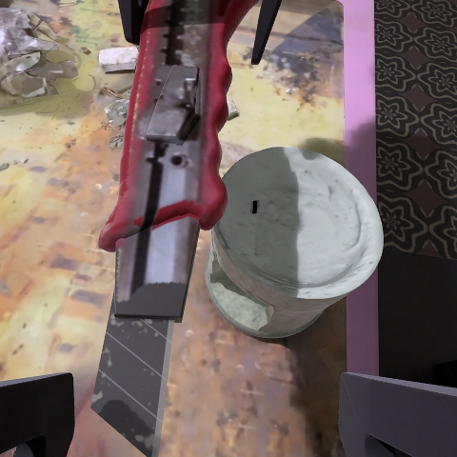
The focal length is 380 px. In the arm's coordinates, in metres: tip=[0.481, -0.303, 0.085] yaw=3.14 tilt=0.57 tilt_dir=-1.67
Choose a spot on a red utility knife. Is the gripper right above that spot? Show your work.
Red utility knife: at (154, 288)
Spot straight below the gripper: (195, 416)
Offset right in the image: about -0.015 m
Offset up in the image: about 0.029 m
Image right, in the arm's axes = (cos(yaw), sin(yaw)) = (cos(3.14), sin(3.14)) = (-1.000, 0.002)
Image up, in the arm's axes = (-sin(yaw), cos(yaw)) = (-0.002, -1.000)
Move = offset right * image right + offset up * image up = -0.015 * (-1.000, 0.002) + 0.029 * (-0.002, -1.000) = (0.015, -0.029) m
New position = tip + move = (0.481, -0.303) + (0.015, -0.029) = (0.496, -0.332) m
Distance to move = sqrt(0.015^2 + (-0.029)^2) = 0.033 m
Lined up (within 0.02 m)? 0.033 >= 0.02, so no
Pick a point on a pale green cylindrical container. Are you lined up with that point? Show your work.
Pale green cylindrical container: at (299, 259)
Spot straight below the gripper: (195, 416)
Offset right in the image: about 0.045 m
Offset up in the image: about 0.063 m
Image right, in the arm's axes = (cos(yaw), sin(yaw)) = (cos(3.14), sin(3.14)) = (-1.000, 0.002)
Image up, in the arm's axes = (-sin(yaw), cos(yaw)) = (-0.002, -1.000)
Move = offset right * image right + offset up * image up = 0.045 * (-1.000, 0.002) + 0.063 * (-0.002, -1.000) = (-0.045, -0.063) m
New position = tip + move = (0.481, -0.303) + (-0.045, -0.063) = (0.436, -0.366) m
Distance to move = sqrt((-0.045)^2 + (-0.063)^2) = 0.077 m
Lined up (within 0.02 m)? 0.077 >= 0.02, so no
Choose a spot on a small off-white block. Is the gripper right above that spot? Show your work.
Small off-white block: at (120, 62)
Spot straight below the gripper: (195, 416)
Offset right in the image: about -0.068 m
Offset up in the image: about 0.265 m
Image right, in the arm's axes = (cos(yaw), sin(yaw)) = (cos(3.14), sin(3.14)) = (-1.000, 0.002)
Image up, in the arm's axes = (-sin(yaw), cos(yaw)) = (-0.002, -1.000)
Move = offset right * image right + offset up * image up = -0.068 * (-1.000, 0.002) + 0.265 * (-0.002, -1.000) = (0.067, -0.265) m
New position = tip + move = (0.481, -0.303) + (0.067, -0.265) = (0.548, -0.568) m
Distance to move = sqrt(0.067^2 + (-0.265)^2) = 0.273 m
Lined up (within 0.02 m)? 0.273 >= 0.02, so no
